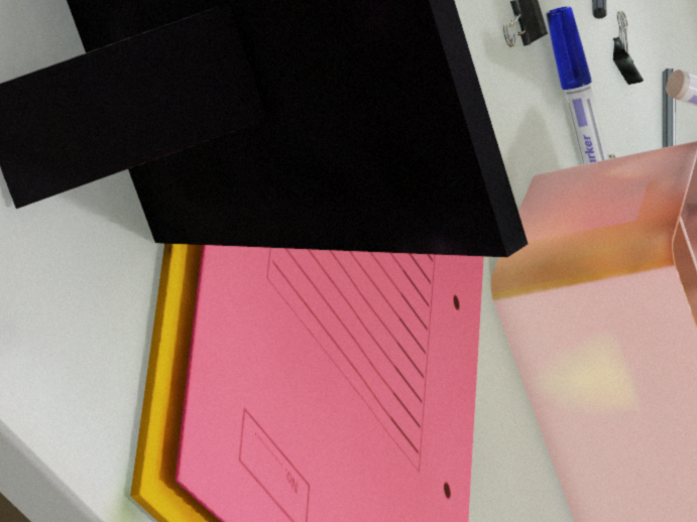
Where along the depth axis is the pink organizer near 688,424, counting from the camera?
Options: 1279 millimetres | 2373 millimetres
1279 millimetres
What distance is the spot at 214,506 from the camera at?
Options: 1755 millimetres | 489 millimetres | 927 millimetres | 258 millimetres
927 millimetres
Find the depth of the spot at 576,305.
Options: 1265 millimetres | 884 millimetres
1265 millimetres
